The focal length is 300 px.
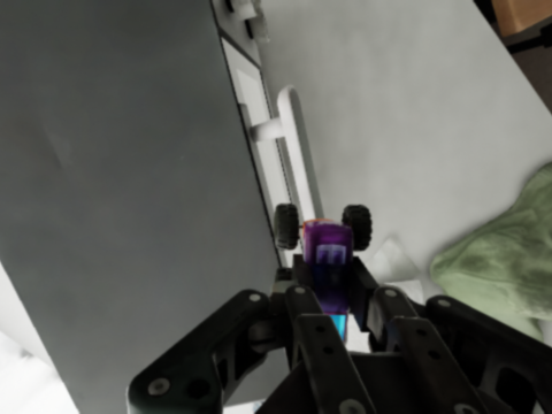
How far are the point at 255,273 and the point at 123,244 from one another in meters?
0.099

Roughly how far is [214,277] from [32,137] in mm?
154

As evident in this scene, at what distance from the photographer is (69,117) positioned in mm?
194

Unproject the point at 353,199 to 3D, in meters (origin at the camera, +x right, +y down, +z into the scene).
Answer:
(0.108, -0.010, 0.428)

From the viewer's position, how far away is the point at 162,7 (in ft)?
0.590

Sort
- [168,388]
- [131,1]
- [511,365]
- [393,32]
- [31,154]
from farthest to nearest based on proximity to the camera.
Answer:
1. [393,32]
2. [31,154]
3. [131,1]
4. [511,365]
5. [168,388]

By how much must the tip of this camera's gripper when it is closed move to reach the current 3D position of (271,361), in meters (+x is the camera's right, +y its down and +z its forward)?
(-0.030, 0.091, 0.079)

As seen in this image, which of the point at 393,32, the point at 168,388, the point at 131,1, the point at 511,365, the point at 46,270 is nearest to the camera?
the point at 168,388

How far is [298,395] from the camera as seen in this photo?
0.078m

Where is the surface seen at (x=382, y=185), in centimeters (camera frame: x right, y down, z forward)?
(14.6, -2.9, 42.4)

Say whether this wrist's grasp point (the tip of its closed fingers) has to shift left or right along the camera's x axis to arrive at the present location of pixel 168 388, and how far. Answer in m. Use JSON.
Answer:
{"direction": "left", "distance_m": 0.053}

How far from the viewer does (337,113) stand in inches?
15.62

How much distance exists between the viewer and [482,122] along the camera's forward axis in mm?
406

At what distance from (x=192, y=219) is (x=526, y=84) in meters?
0.449

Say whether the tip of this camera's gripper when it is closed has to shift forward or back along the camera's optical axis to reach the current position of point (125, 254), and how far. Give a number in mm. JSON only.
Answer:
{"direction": "forward", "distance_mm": 51}

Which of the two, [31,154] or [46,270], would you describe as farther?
[46,270]

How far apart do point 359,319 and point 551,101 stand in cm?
144.2

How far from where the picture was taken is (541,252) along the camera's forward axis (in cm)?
41.9

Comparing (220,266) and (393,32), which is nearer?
(220,266)

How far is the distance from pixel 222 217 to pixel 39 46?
6.08 inches

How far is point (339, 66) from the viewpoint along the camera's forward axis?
38.2 centimetres

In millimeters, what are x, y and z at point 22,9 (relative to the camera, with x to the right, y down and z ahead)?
(-152, -118, 178)

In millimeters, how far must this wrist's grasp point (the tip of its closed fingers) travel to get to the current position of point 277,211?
41

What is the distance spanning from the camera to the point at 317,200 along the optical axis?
0.220m

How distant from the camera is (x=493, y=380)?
10.1 cm

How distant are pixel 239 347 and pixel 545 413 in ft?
0.311
